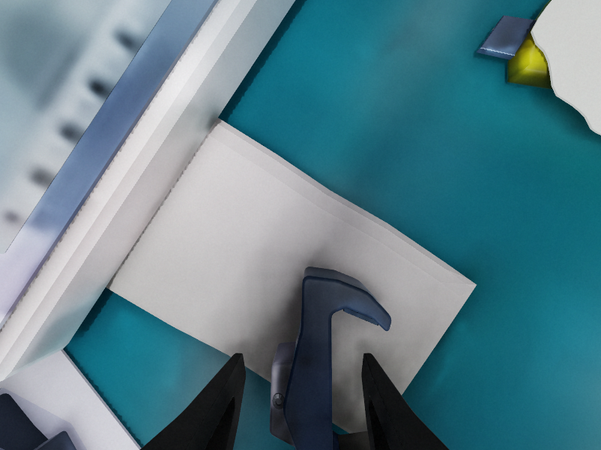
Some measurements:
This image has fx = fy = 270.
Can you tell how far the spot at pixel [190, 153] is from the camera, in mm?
roughly 119 mm
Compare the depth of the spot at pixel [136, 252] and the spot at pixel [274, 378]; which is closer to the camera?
the spot at pixel [274, 378]
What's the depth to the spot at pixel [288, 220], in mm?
roughly 121 mm
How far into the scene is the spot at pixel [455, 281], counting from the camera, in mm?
roughly 117 mm
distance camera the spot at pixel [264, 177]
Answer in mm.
roughly 122 mm
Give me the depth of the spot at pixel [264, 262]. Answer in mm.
roughly 121 mm
